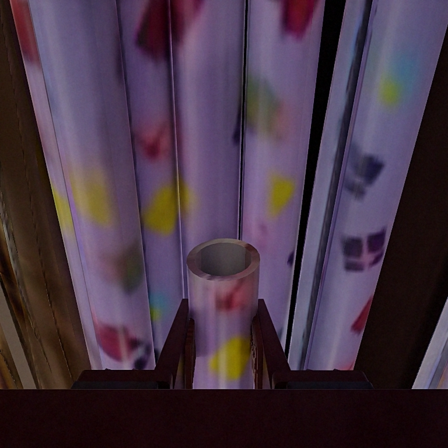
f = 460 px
The fingertips would draw even with the brown strip @ 11,289 after a forward move of 5.0 cm.
With the gripper as reference, the brown strip @ 11,289 sits to the left.
